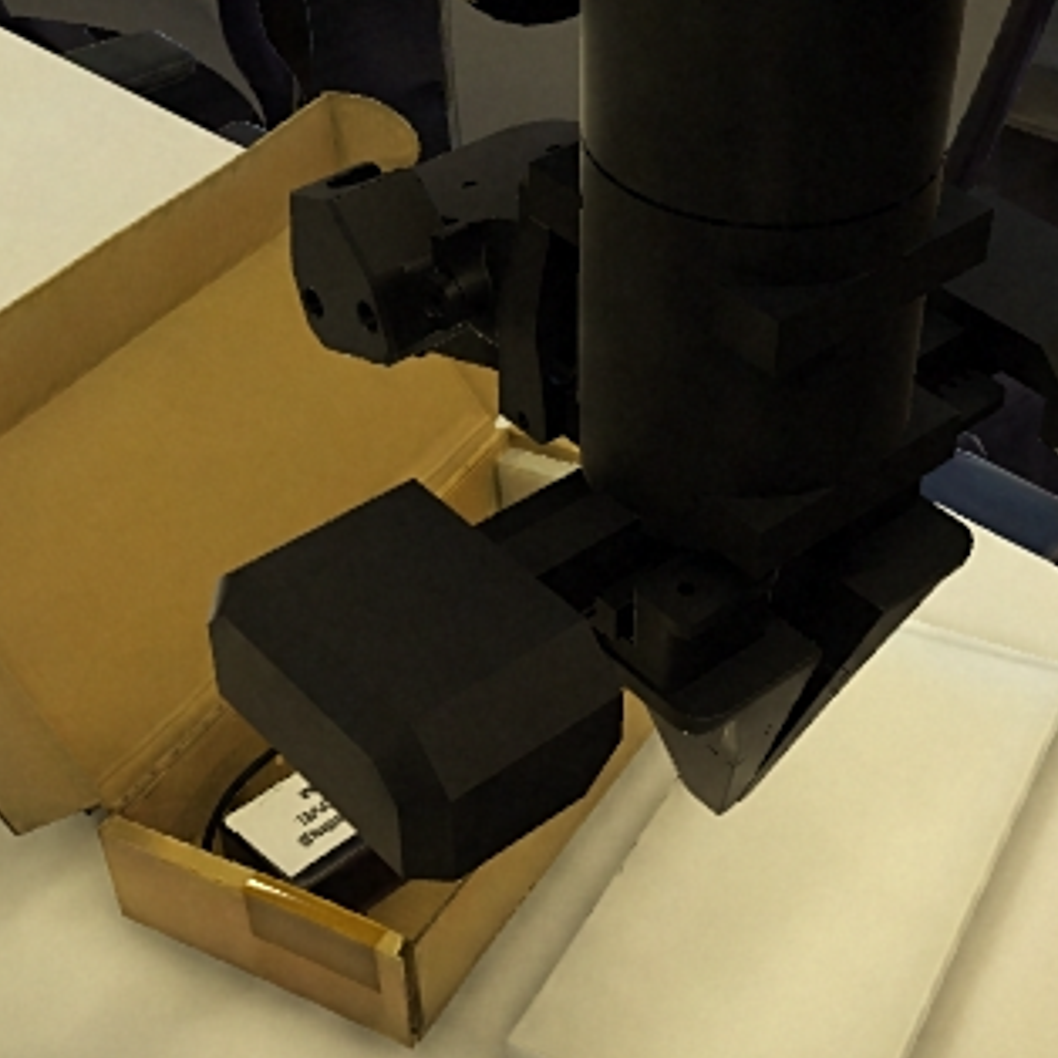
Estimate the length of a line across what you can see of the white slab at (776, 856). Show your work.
True size ≈ 11.5 cm
Endpoints: (660, 804), (960, 940)
Apparent size = √((960 - 660)² + (940 - 804)²) = 329 px
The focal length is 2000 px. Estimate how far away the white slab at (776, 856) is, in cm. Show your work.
Distance = focal length · true size / apparent size = 2000 · 11.5 / 329 = 69.9 cm
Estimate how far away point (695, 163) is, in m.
0.285
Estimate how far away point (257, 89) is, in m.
1.539
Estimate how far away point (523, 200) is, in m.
0.327
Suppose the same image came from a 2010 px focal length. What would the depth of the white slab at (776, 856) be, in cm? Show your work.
Distance = focal length · true size / apparent size = 2010 · 11.5 / 329 = 70.3 cm
